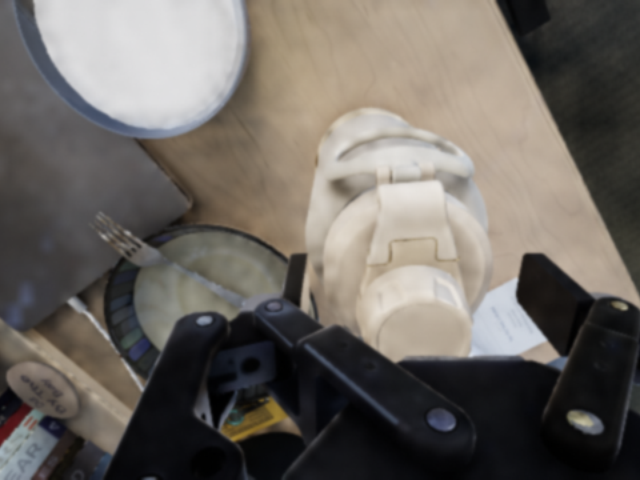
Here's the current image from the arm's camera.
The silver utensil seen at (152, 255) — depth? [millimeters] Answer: Somewhere near 359 millimeters.
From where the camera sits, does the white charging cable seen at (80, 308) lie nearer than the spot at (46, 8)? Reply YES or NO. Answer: NO
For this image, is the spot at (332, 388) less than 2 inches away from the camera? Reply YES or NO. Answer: NO
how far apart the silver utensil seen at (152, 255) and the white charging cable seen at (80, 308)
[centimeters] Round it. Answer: Estimated: 15 centimeters.
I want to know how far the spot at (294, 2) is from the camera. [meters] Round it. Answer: Somewhere near 0.33 meters.
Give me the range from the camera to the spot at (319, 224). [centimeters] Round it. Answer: That's 19 centimeters.
